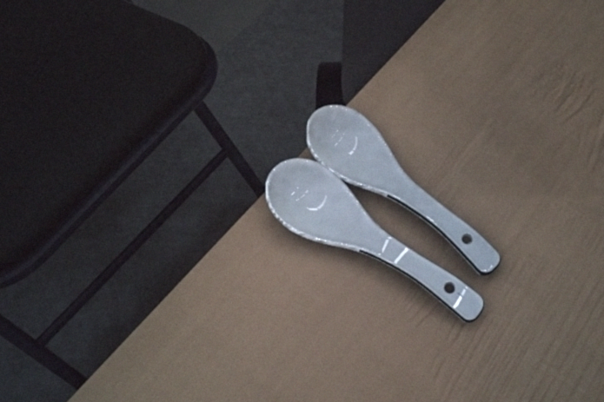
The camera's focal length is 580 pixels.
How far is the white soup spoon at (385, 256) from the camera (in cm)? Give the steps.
Physical size ≈ 13.5 cm
Edge pixels: (271, 171), (473, 322)
Apparent size = √((473 - 271)² + (322 - 171)²) = 252 px
Distance from the camera = focal length · physical size / apparent size = 580 · 13.5 / 252 = 31.1 cm
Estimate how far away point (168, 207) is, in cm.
88.5
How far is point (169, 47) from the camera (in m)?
0.66
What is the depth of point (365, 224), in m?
0.32
